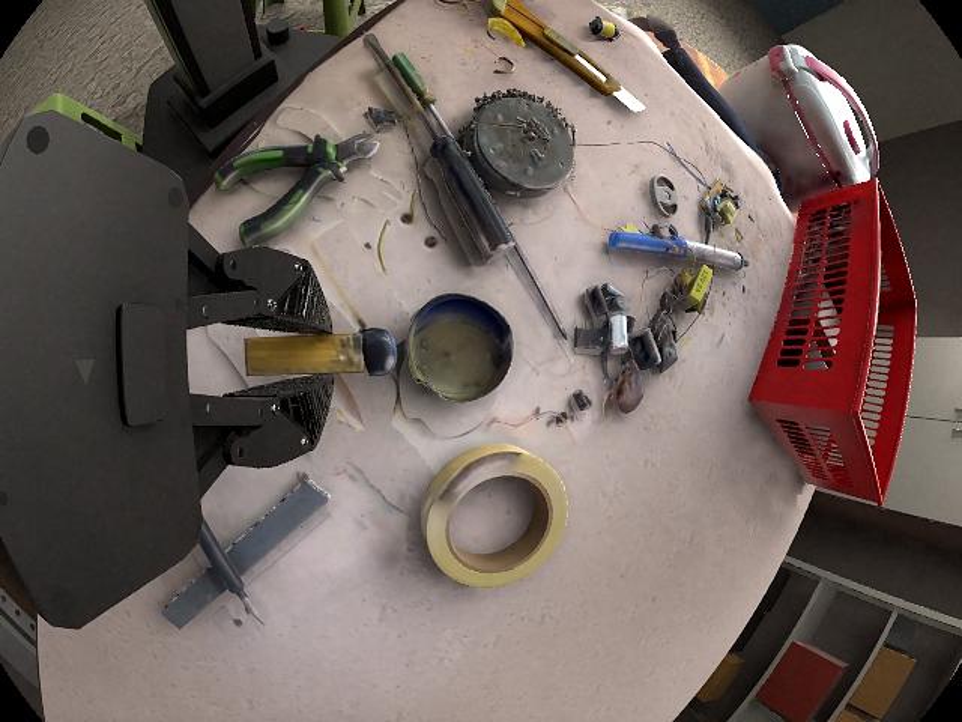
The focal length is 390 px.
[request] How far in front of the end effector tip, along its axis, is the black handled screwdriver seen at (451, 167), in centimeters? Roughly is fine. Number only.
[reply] 4
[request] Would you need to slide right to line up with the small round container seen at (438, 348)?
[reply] yes
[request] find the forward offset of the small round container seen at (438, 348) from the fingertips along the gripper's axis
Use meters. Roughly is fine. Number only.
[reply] 0.05
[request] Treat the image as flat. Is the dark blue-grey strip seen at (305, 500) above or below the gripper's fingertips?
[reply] below
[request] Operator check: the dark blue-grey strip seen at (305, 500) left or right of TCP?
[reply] left
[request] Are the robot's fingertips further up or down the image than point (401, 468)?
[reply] up
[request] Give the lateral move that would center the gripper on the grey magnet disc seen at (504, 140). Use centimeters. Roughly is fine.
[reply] 9 right
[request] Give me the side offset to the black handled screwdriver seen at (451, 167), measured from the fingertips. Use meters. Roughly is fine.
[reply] 0.06 right
